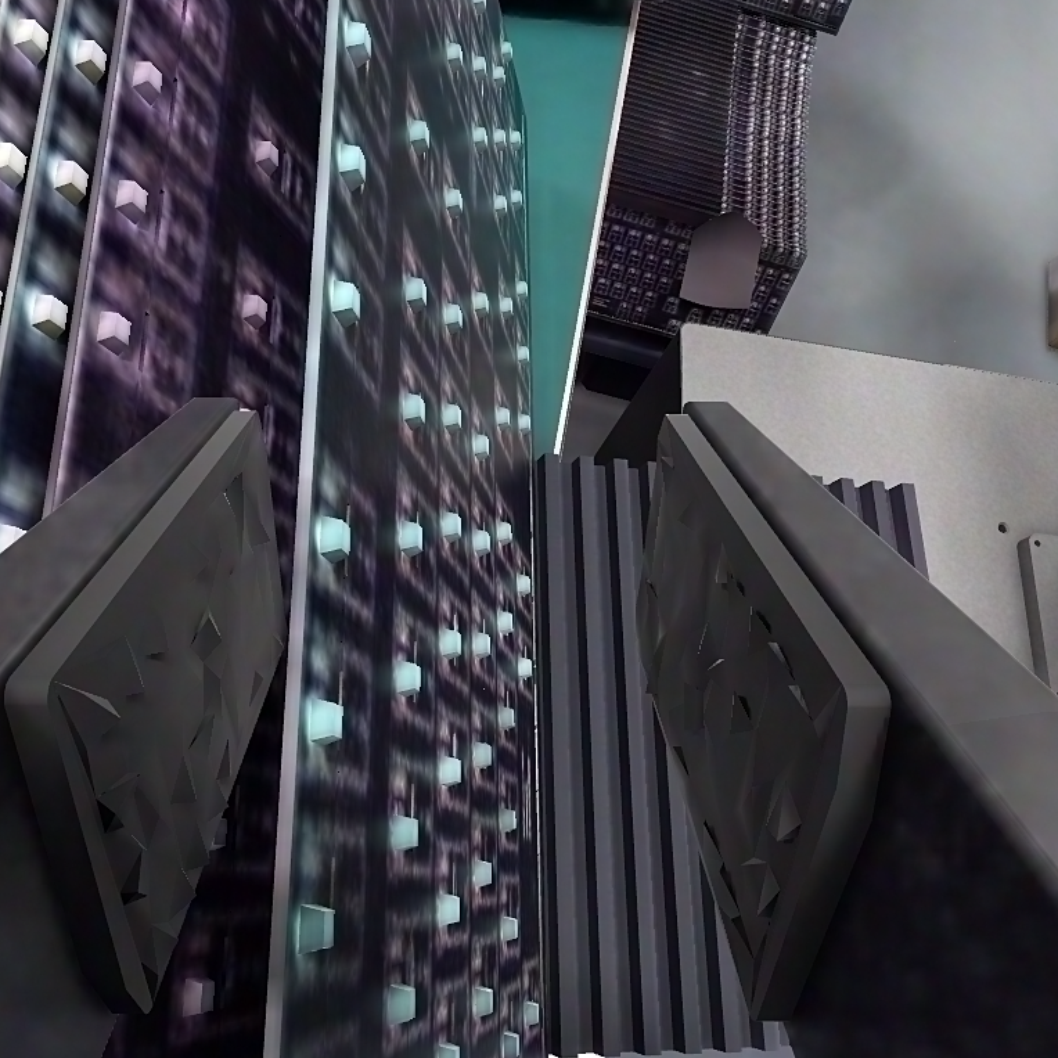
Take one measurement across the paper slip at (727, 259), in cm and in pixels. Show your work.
Physical size ≈ 7.7 cm
Edge pixels: (688, 252), (757, 266)
Size in the image = √((757 - 688)² + (266 - 252)²) = 70 px
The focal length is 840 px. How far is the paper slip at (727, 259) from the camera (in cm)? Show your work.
Distance from the camera = focal length · physical size / size in the image = 840 · 7.7 / 70 = 92.4 cm
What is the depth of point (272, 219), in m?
0.13
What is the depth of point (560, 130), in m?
0.28
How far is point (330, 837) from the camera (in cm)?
8.3
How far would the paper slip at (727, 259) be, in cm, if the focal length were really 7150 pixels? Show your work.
Distance from the camera = focal length · physical size / size in the image = 7150 · 7.7 / 70 = 786.5 cm
